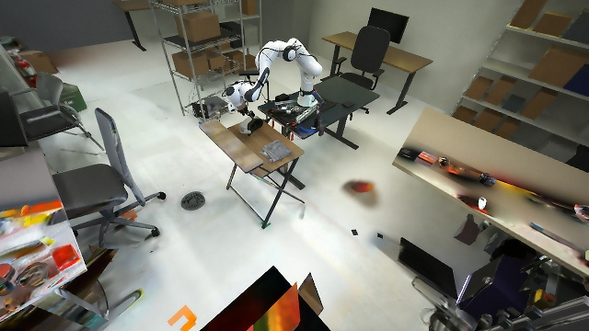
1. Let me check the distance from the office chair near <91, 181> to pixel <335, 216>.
I'd say 199 centimetres.
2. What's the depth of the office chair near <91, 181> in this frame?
Roughly 171 centimetres.
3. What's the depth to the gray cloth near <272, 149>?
177 centimetres from the camera.
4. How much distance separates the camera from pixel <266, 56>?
Close to 156 centimetres.
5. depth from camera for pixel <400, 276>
191 centimetres from the camera.
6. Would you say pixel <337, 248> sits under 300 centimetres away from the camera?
yes
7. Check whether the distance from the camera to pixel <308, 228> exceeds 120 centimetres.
yes
